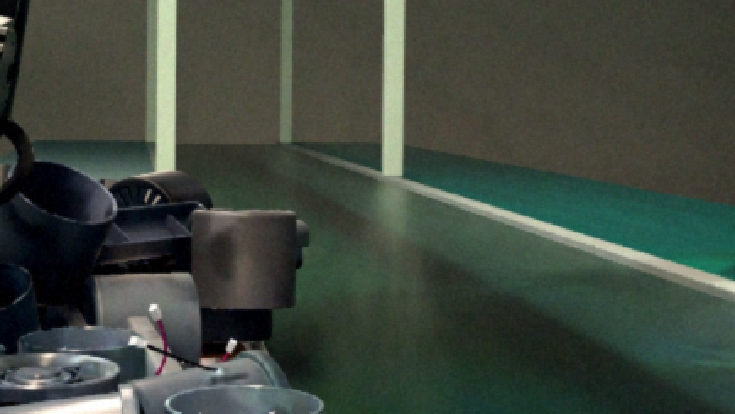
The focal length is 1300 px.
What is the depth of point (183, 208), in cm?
80.4
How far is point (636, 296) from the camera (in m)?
1.101
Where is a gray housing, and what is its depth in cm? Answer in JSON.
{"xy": [264, 277], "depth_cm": 72.9}
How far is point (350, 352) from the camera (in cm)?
84.8
